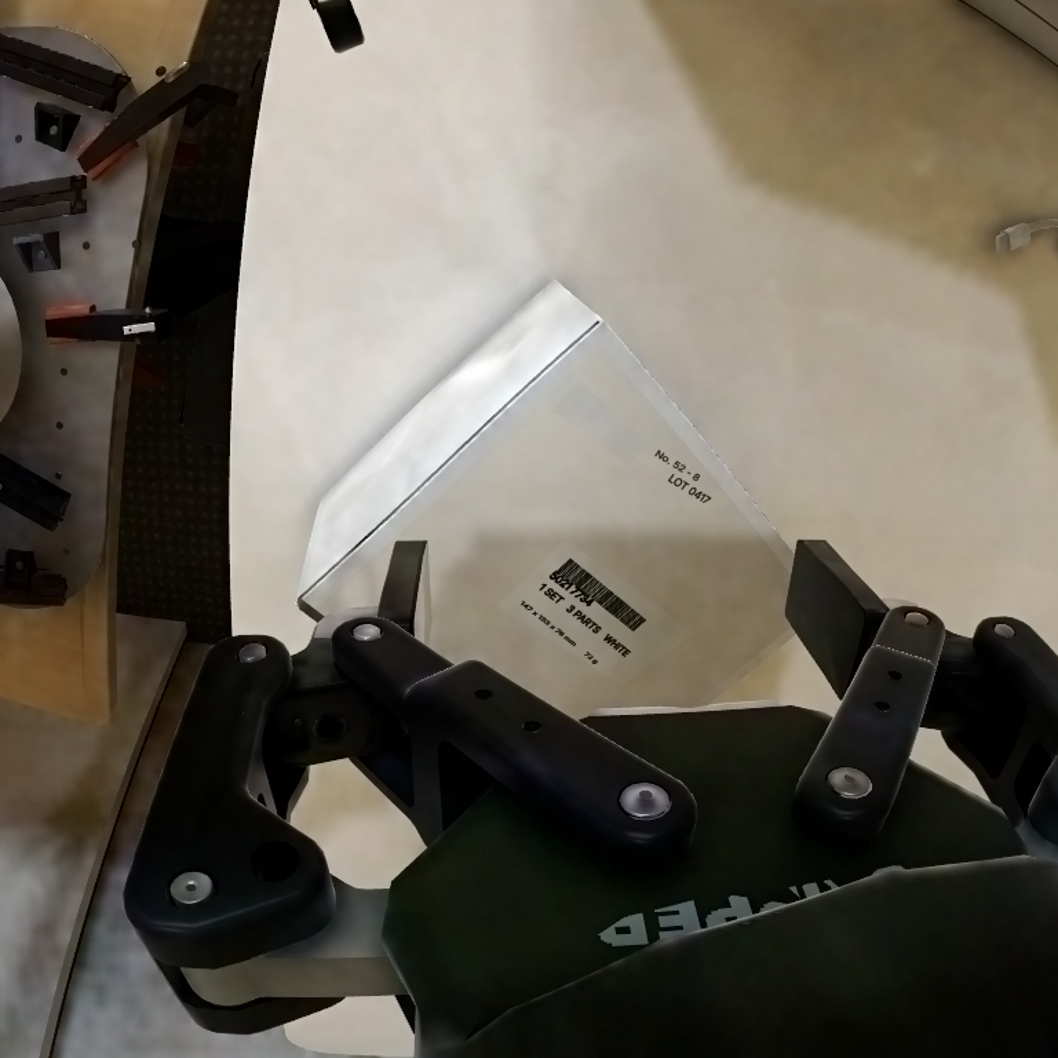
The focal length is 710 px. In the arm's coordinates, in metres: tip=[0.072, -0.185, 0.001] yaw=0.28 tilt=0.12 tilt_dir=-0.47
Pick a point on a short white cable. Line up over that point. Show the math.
Short white cable: pixel (1011, 239)
Going straight down, the gripper lands at: (572, 475)
Offset right in the picture ≈ 0.217 m
Offset up in the picture ≈ 0.092 m
Picture right, in the arm's axes = (cos(yaw), sin(yaw)) = (cos(0.28), sin(0.28)) = (0.961, 0.276)
Picture up, in the arm's axes = (-sin(yaw), cos(yaw)) = (-0.276, 0.961)
Move = offset right × picture right + offset up × picture up = 0.217 × (0.961, 0.276) + 0.092 × (-0.276, 0.961) = (0.183, 0.148) m
Target = tip + move = (0.072, -0.185) + (0.183, 0.148) = (0.255, -0.037) m
Length of the move = √(0.183² + 0.148²) = 0.235 m
Lined up before the move (within 0.02 m)? 0.235 ≥ 0.02, so no
